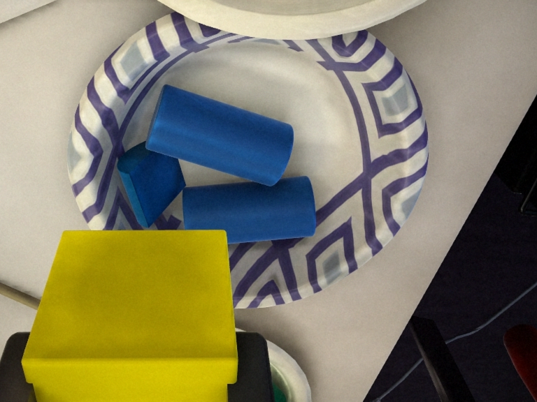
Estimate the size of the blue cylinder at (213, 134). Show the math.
Actual span ≈ 6.1 cm
Edges: (153, 115), (289, 159)
Apparent span = √((289 − 153)² + (159 − 115)²) = 143 px
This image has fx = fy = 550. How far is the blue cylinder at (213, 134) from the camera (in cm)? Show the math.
Distance = focal length × actual span / apparent span = 550 × 6.1 / 143 = 23.5 cm
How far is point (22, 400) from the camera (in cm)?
7.5
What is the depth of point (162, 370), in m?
0.075
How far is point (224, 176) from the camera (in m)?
0.271
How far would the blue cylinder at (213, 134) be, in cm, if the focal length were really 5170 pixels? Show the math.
Distance = focal length × actual span / apparent span = 5170 × 6.1 / 143 = 220.5 cm
